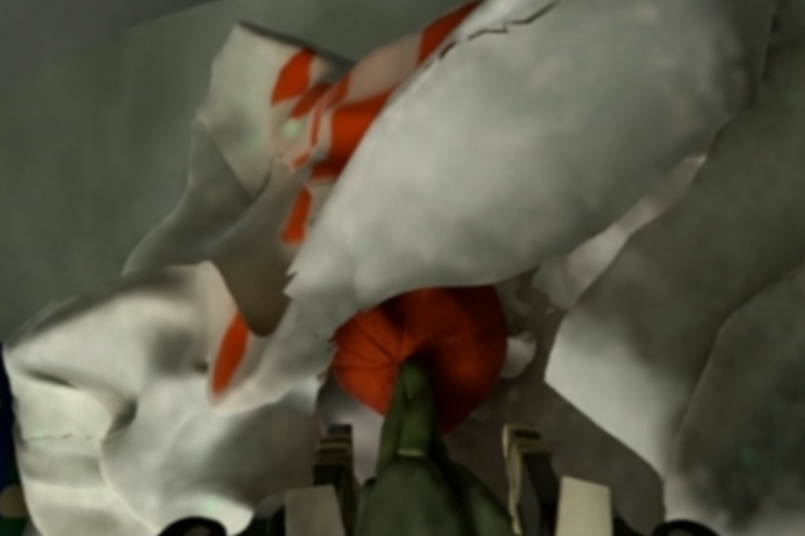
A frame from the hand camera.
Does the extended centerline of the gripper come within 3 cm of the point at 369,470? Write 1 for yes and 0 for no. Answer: 0
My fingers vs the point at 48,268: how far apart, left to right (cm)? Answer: 24 cm to the left.
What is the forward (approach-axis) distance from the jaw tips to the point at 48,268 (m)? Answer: 0.19 m.
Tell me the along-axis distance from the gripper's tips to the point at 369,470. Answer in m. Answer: 0.09 m.
